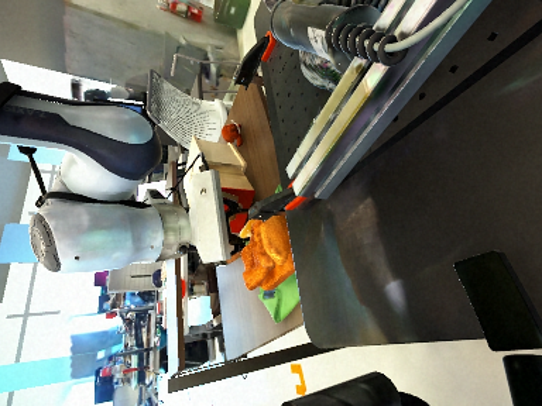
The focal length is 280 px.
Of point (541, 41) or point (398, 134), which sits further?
point (398, 134)

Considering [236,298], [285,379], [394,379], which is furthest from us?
[285,379]

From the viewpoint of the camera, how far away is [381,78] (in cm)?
19.8

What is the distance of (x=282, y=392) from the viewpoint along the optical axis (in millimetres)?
1725

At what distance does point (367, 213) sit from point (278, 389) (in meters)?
1.901

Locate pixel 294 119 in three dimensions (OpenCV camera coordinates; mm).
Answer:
(31, -111, 374)

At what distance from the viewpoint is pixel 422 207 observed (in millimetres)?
216

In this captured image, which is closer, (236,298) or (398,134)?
(398,134)

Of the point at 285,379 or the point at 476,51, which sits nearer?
the point at 476,51

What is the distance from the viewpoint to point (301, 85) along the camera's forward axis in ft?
1.199

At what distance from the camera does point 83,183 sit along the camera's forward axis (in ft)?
1.154

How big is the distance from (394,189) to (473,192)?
0.202 ft

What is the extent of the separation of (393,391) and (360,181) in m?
0.176

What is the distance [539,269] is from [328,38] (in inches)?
8.38

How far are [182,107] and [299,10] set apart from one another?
138.0 centimetres

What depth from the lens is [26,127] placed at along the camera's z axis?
10.96 inches

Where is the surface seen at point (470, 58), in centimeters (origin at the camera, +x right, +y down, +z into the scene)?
(13.0, -9.4, 18.3)

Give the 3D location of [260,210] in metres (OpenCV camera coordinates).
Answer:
(-0.014, 0.010, 0.374)

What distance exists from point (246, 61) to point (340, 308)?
0.403m

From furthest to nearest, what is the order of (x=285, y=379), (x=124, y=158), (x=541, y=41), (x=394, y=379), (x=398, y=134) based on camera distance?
(x=285, y=379) → (x=394, y=379) → (x=124, y=158) → (x=398, y=134) → (x=541, y=41)

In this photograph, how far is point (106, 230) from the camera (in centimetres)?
34.0

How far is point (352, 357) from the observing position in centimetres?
127.0

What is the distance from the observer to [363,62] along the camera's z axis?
0.214 meters
